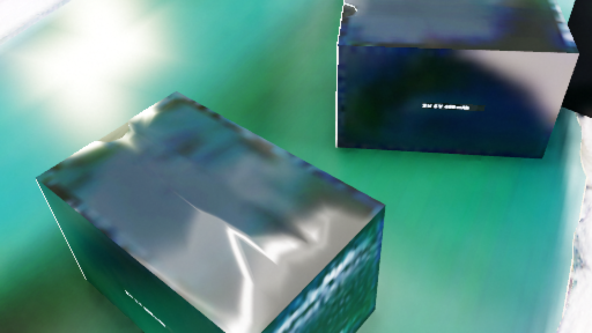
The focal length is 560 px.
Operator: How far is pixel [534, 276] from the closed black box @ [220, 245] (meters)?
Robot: 0.153 metres.
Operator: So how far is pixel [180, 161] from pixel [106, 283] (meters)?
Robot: 0.063 metres.
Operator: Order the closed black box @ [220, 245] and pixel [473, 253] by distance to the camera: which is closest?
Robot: The closed black box @ [220, 245].
